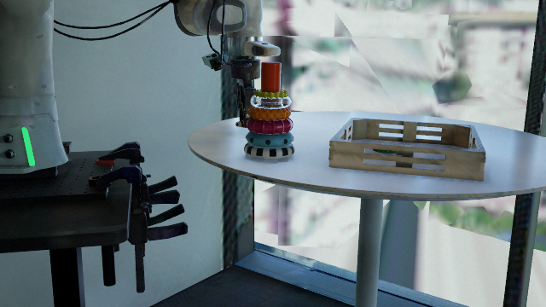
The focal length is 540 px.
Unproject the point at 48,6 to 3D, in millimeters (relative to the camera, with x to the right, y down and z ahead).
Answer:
(-404, -264, 974)

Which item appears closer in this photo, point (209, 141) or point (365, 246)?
point (209, 141)

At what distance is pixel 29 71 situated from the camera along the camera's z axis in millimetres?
1028

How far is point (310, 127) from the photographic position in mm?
1480

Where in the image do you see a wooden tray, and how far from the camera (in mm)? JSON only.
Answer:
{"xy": [354, 152], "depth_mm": 1030}

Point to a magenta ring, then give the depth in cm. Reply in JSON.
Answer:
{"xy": [287, 123], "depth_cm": 109.9}

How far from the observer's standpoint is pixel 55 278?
1.128 metres

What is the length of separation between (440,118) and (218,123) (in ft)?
2.259

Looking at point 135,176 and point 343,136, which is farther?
point 343,136

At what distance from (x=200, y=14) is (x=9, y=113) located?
0.468 meters

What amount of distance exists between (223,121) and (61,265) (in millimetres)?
608

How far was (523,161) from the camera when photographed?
1.137m

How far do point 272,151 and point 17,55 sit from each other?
0.513 m

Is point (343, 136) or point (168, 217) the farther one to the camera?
point (343, 136)

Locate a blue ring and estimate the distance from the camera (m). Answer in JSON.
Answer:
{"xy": [281, 140], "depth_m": 1.087}

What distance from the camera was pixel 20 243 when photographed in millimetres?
809

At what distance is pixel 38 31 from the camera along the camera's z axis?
1.004m

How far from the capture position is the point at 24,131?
1.029 metres

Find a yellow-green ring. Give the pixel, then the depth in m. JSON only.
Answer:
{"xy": [272, 95], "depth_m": 1.080}

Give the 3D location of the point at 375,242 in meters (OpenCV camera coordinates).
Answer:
(0.261, 0.226, 1.377)

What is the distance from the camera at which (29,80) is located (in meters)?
1.032
